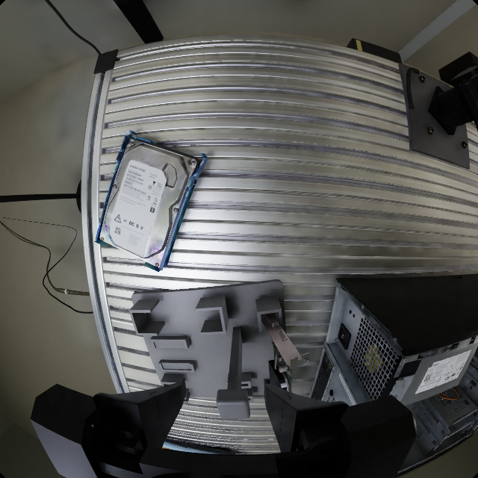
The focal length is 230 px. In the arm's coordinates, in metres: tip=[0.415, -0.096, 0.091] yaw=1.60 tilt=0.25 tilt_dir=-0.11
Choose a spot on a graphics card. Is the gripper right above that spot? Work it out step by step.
Graphics card: pixel (280, 372)
Where the gripper would land: (234, 304)
Error right in the image ≈ 0.059 m
Error up in the image ≈ -0.066 m
Image right, in the arm's axes = (cos(yaw), sin(yaw)) = (cos(1.60), sin(1.60)) = (-0.029, 1.000)
Image up, in the arm's axes = (-sin(yaw), cos(yaw)) = (-1.000, -0.029)
Move = error right × image right + error up × image up = 0.059 × (-0.029, 1.000) + (-0.066) × (-1.000, -0.029) = (0.064, 0.061) m
Goal = tip + move = (0.415, -0.096) + (0.064, 0.061) = (0.479, -0.035) m
Distance to move = √(0.064² + 0.061²) = 0.088 m
Lined up (within 0.02 m)? 0.088 ≥ 0.02, so no
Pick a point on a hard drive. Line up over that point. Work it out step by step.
Hard drive: pixel (156, 176)
Where the gripper would land: (234, 304)
Error right in the image ≈ -0.094 m
Error up in the image ≈ 0.168 m
Image right, in the arm's axes = (cos(yaw), sin(yaw)) = (cos(1.60), sin(1.60)) = (-0.029, 1.000)
Image up, in the arm's axes = (-sin(yaw), cos(yaw)) = (-1.000, -0.029)
Move = error right × image right + error up × image up = -0.094 × (-0.029, 1.000) + 0.168 × (-1.000, -0.029) = (-0.165, -0.099) m
Goal = tip + move = (0.415, -0.096) + (-0.165, -0.099) = (0.250, -0.195) m
Distance to move = √((-0.165)² + (-0.099)²) = 0.192 m
Lined up before the move (within 0.02 m)? 0.192 ≥ 0.02, so no
